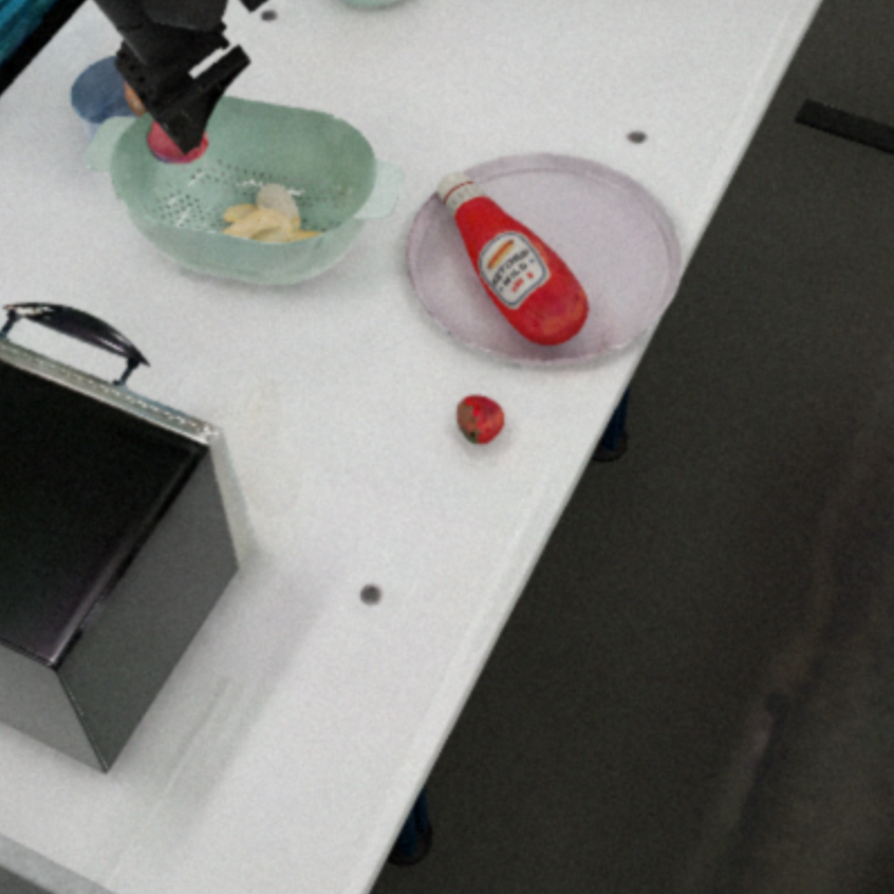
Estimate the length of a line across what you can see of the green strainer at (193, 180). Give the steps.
Physical size ≈ 30.4 cm
Endpoints: (85, 163), (389, 213)
Apparent size = √((389 − 85)² + (213 − 163)²) = 308 px
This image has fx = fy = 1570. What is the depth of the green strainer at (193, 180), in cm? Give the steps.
Distance from the camera = focal length × physical size ÷ apparent size = 1570 × 30.4 ÷ 308 = 155.0 cm
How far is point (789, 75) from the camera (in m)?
2.515
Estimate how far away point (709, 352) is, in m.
2.198
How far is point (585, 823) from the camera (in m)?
1.812
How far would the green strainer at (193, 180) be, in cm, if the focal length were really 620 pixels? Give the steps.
Distance from the camera = focal length × physical size ÷ apparent size = 620 × 30.4 ÷ 308 = 61.2 cm
